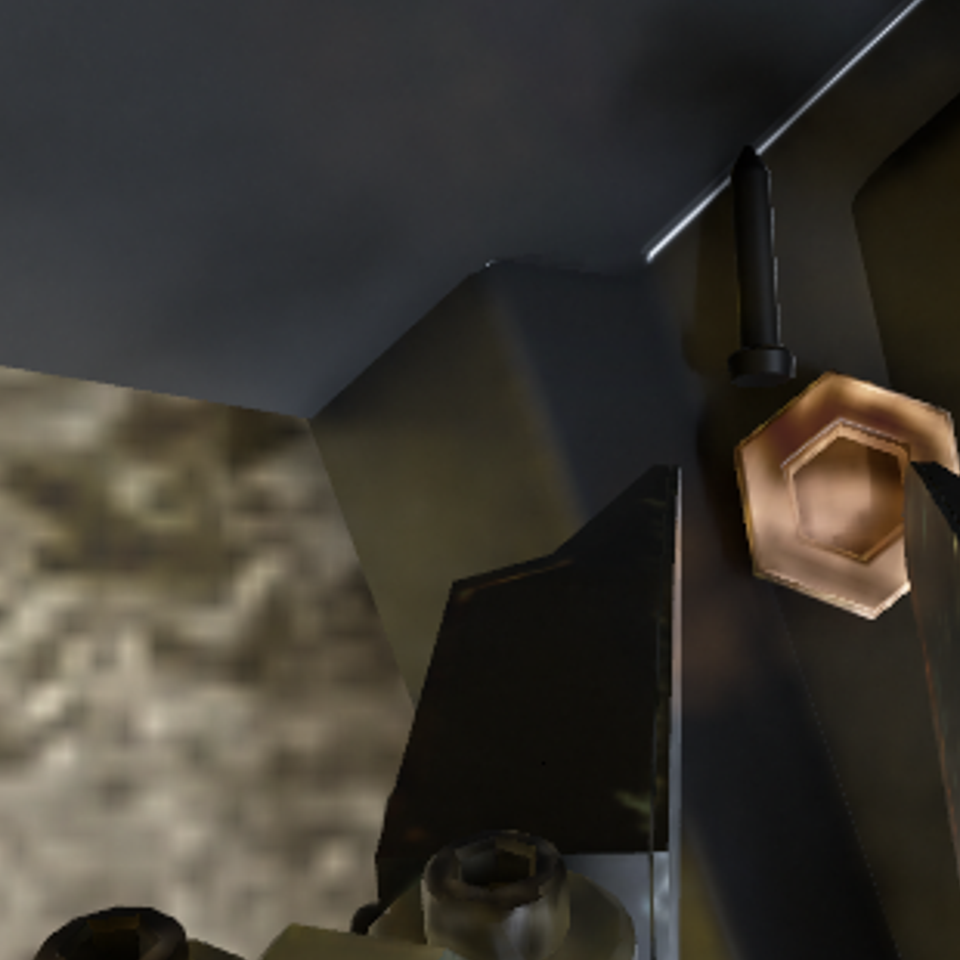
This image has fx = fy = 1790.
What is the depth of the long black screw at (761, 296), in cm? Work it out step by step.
Real size ≈ 2.5 cm
Edges: (761, 161), (761, 386)
Size in pixels = 386 - 161 = 225 px
Depth = focal length * real size / size in pixels = 1790 * 2.5 / 225 = 19.9 cm
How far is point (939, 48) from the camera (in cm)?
20.5
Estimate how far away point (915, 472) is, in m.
0.125
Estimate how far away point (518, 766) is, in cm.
7.9
